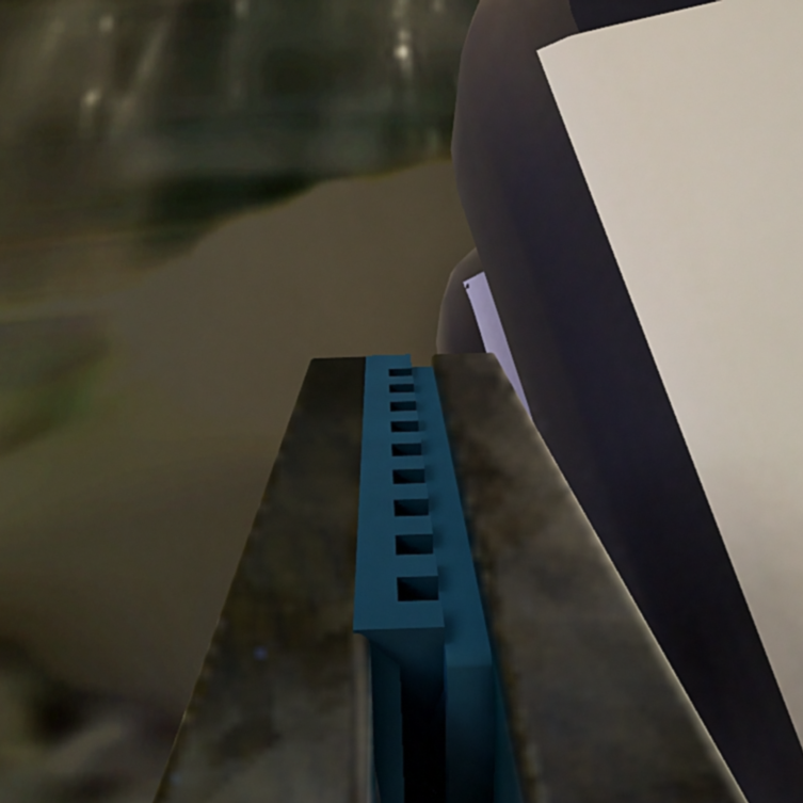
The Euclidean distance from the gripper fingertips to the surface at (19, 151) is 0.211 m.
